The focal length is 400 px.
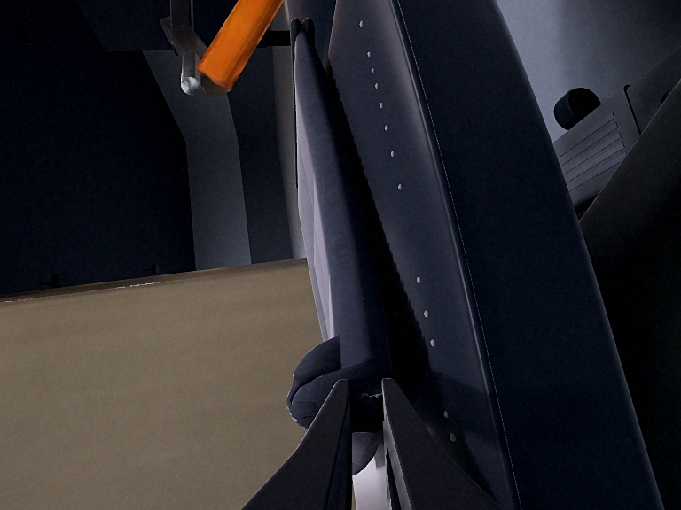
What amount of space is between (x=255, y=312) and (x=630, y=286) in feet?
1.146

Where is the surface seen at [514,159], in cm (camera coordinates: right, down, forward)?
(5.0, -2.7, 11.2)

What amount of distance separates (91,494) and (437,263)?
0.445 meters

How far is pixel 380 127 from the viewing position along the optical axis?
0.130 meters

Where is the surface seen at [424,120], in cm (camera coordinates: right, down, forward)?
(2.4, -3.8, 11.0)

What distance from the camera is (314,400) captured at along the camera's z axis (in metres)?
0.100

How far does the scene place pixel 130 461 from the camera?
395 mm

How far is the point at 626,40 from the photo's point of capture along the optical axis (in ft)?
1.678

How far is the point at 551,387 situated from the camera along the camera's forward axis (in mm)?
96

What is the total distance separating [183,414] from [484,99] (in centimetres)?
41.4

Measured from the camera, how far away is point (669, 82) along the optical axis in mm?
400

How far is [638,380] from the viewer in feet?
0.563

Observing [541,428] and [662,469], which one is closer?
[541,428]

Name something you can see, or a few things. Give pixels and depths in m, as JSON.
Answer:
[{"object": "dark grey cloth", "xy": [354, 300], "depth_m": 0.115}]

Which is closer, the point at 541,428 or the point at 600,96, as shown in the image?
the point at 541,428

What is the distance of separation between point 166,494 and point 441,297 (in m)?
0.414

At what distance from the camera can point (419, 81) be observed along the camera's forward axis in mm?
113

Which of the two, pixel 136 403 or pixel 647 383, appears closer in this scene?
pixel 647 383
